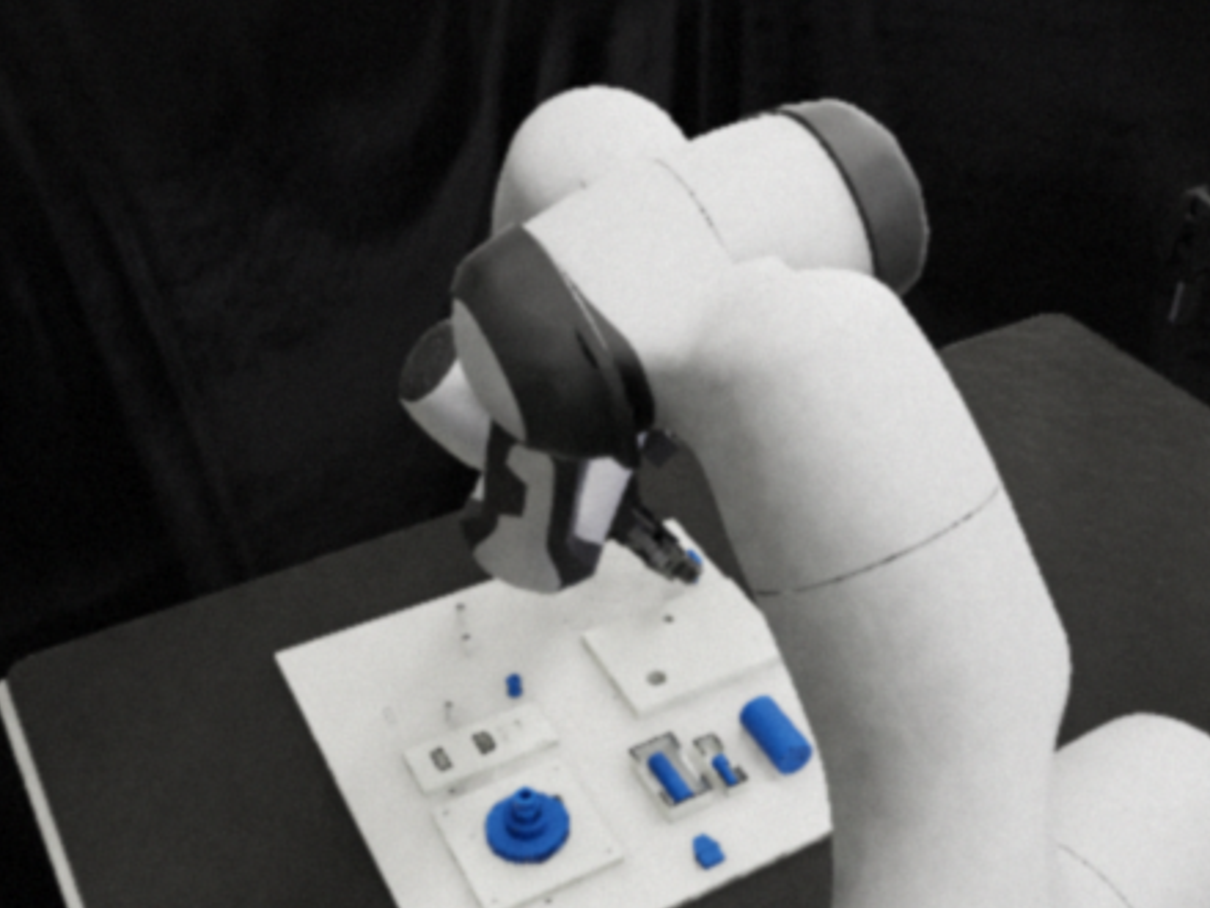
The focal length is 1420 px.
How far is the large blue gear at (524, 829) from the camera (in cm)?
103.1
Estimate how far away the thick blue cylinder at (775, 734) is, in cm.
111.6
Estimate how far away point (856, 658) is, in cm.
53.6
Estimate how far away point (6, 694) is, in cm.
115.9
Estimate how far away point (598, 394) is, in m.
0.567
